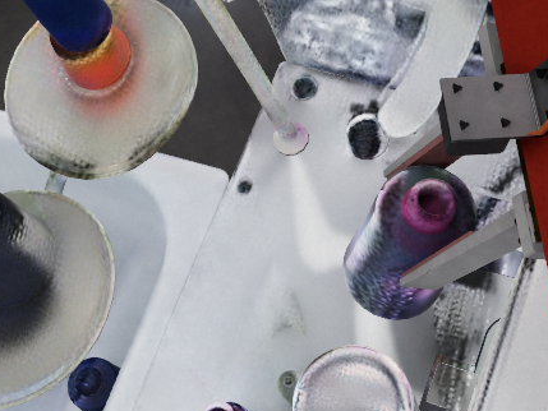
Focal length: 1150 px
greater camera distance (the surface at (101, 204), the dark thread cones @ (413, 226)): the surface at (101, 204)
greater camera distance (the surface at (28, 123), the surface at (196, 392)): the surface at (196, 392)
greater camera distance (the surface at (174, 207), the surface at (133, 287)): the surface at (133, 287)
